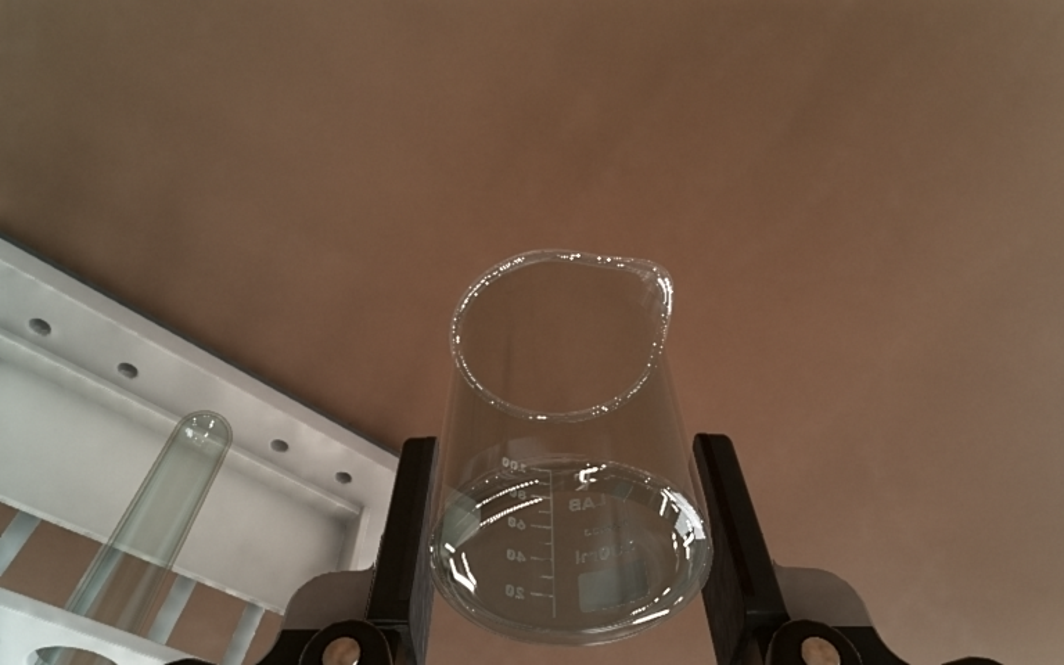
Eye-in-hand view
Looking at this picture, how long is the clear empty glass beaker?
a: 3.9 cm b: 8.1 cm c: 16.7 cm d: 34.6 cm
b
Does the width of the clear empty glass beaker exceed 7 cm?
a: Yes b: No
b
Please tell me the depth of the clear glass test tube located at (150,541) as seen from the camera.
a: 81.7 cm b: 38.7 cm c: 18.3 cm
c
